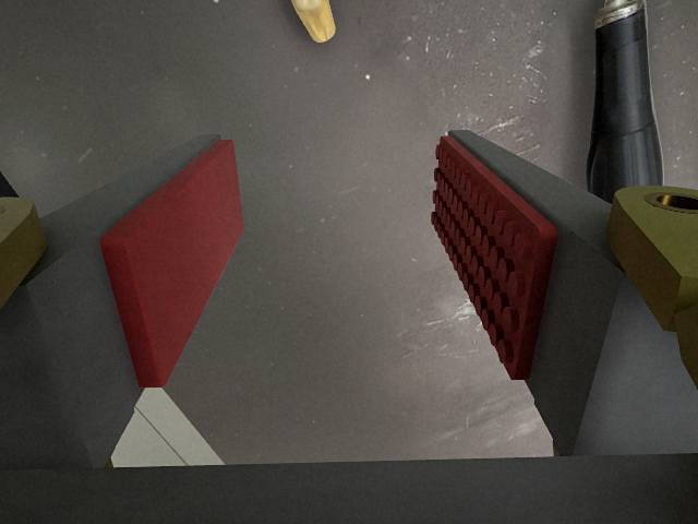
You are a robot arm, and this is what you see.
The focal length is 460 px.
To grab the point at (501, 144), do I steer left or right? Right.
For alignment with the point at (528, 96), what lateral step should the arm take? (Unit: centimetres) 7.6 centimetres to the right.
Point the gripper at the point at (332, 229): going by the camera picture, up or down? Down.
How much does the wrist need to advance for the fingertips to be even with the point at (332, 229)? (Unit: centimetres) ~9.0 centimetres.
Question for the scene: gripper goes 7 centimetres ahead in its facing direction — is the point at (501, 144) still beyond it? Write 1 for yes and 0 for no. 1
Along the direction of approach, how far does the point at (528, 96) lie ahead of the tips? (Unit: centimetres) ~9.0 centimetres.
lateral delta fingertips to the point at (332, 229)
(Unit: centimetres) 0.3 centimetres to the left.
